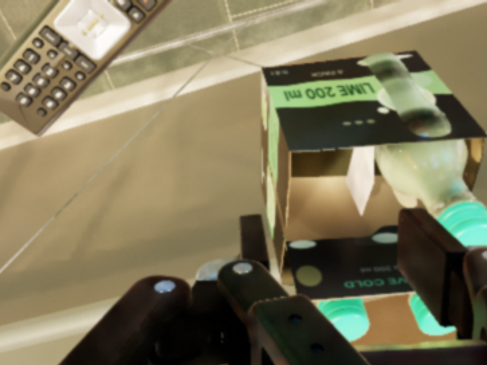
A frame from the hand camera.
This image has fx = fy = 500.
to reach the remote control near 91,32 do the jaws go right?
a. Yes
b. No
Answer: b. No
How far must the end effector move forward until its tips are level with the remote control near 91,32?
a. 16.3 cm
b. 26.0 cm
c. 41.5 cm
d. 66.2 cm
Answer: a. 16.3 cm
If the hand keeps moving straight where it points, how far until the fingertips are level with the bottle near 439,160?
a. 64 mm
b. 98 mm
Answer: b. 98 mm
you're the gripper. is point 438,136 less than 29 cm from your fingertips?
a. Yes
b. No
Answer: a. Yes
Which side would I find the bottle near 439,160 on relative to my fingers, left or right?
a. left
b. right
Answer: b. right
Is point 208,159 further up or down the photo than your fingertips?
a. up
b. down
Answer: a. up
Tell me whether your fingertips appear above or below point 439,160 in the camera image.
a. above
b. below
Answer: b. below
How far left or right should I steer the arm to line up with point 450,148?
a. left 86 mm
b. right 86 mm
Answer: b. right 86 mm
